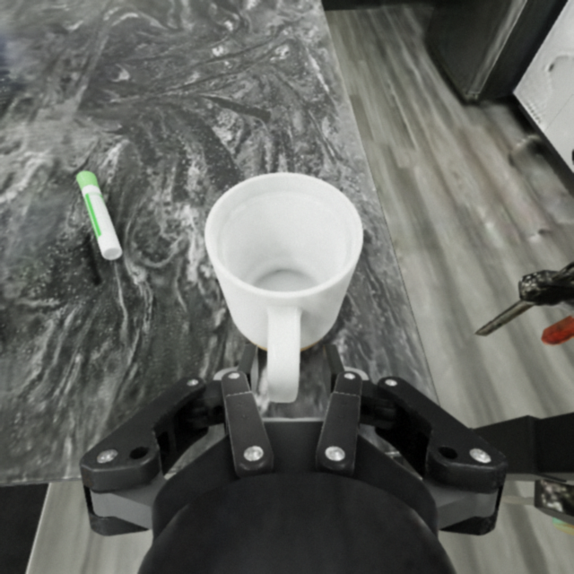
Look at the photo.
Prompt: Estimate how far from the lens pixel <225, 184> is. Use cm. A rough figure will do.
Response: around 35 centimeters

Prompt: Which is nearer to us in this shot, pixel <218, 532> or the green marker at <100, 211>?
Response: pixel <218, 532>

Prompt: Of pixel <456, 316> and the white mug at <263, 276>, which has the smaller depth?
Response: the white mug at <263, 276>

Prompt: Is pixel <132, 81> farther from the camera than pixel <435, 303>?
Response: no

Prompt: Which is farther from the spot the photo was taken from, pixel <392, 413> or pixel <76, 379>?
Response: pixel <76, 379>

